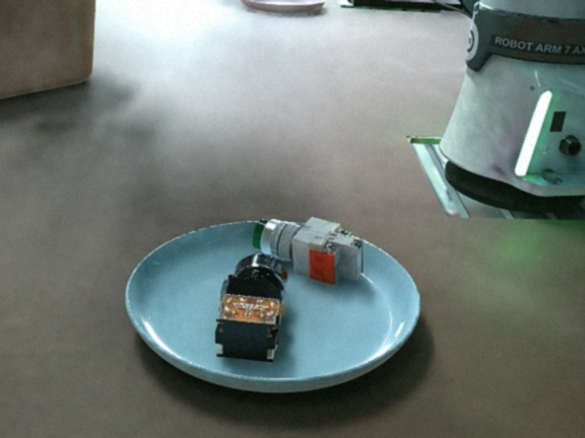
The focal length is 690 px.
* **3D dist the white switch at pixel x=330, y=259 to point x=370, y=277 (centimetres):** 3.7
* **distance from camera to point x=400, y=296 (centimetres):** 45.1
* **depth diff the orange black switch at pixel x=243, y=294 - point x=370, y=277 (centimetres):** -7.5
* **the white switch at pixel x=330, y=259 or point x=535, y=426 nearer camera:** point x=535, y=426
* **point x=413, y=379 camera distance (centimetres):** 39.4
